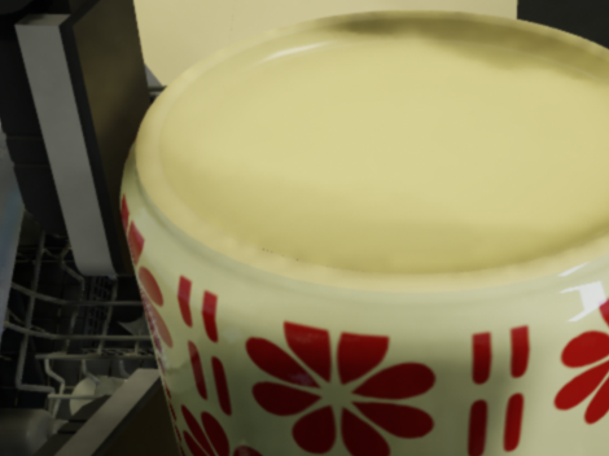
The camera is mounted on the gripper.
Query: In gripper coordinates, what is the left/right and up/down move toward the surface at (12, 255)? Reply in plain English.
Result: To center the surface at (12, 255) on the tool axis, the gripper moves 19.4 centimetres to the left and 2.4 centimetres down.
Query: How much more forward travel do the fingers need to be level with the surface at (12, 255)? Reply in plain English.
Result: The gripper's remaining advance to be level with the surface at (12, 255) is 22.1 centimetres.
